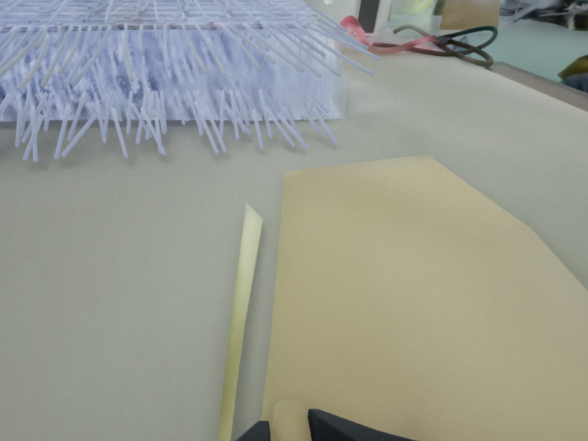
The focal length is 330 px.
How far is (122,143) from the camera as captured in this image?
0.689ft

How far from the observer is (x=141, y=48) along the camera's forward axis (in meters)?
0.222

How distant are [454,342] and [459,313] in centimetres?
1.4

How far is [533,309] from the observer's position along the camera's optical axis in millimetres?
128

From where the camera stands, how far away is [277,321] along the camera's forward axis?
0.383ft

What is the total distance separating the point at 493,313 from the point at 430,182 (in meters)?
0.097

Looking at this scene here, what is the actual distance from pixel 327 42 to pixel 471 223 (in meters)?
0.275

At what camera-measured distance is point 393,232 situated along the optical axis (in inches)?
6.45

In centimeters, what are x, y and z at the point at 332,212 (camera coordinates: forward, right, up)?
(17.7, 1.9, 0.4)

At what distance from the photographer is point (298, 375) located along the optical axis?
3.96 inches

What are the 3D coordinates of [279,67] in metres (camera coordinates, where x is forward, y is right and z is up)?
(0.300, -0.014, 0.131)

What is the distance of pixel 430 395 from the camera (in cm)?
9.9

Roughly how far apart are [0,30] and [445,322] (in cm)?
33.1

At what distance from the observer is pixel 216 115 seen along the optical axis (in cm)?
27.2

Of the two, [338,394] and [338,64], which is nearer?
[338,394]

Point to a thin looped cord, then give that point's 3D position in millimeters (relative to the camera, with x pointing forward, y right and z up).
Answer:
[441,39], at (586, 232, 289)

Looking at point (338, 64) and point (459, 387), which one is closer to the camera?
point (459, 387)

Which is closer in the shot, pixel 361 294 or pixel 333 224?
pixel 361 294
